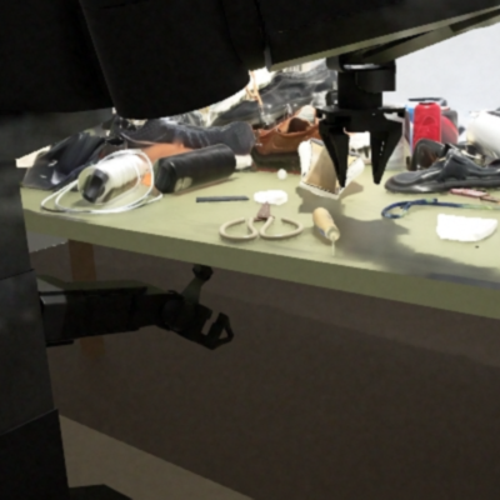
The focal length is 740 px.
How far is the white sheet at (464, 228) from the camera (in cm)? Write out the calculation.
Real size: about 6.6 cm
Opposite edges: (437, 226), (492, 231)
Apparent size = sqrt((492 - 437)^2 + (231 - 226)^2) = 55 px
Depth = focal length * real size / apparent size = 740 * 6.6 / 55 = 88.8 cm
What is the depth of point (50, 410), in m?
0.74
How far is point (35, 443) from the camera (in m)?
0.73
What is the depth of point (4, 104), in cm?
69.5
